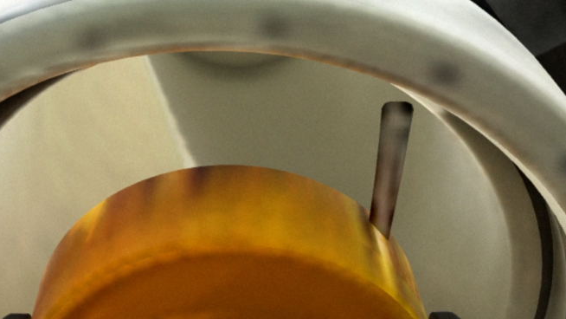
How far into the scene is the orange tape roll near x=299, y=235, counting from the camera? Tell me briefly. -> It's roughly 9.6 cm from the lens.
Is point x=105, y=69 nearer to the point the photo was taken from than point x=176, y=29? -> no
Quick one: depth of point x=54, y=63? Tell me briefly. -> I'd estimate 8.4 cm.
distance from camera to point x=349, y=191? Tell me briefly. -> It's about 20.5 cm away.
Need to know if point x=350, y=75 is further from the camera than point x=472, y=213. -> yes
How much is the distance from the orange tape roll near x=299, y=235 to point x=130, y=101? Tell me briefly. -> I get 14.3 cm.
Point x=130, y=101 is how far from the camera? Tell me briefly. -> 23.0 cm, roughly.
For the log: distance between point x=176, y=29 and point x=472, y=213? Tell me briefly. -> Best guess: 7.8 cm.
